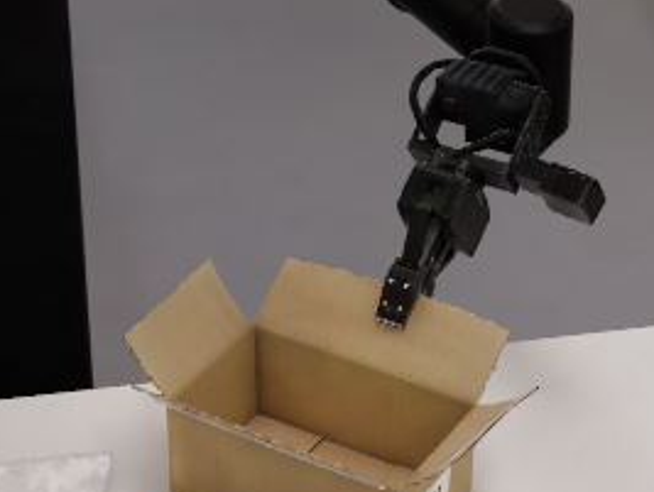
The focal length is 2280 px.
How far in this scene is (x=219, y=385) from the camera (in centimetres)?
194.6

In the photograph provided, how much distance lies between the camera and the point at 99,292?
144.65 inches

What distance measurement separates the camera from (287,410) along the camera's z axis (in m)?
2.000

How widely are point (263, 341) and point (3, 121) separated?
60.3cm

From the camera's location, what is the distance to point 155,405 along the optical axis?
204.4 centimetres

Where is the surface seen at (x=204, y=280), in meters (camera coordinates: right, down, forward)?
(-0.104, 0.029, 1.944)

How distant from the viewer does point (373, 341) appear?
1930 mm

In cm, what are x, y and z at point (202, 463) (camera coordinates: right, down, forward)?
(-10.3, 18.0, 188.3)

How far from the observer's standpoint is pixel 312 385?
197.0 centimetres

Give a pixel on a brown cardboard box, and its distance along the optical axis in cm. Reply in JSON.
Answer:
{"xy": [287, 458], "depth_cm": 182.3}

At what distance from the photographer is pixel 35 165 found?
8.180 feet

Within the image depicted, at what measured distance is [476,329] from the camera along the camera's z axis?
75.02 inches
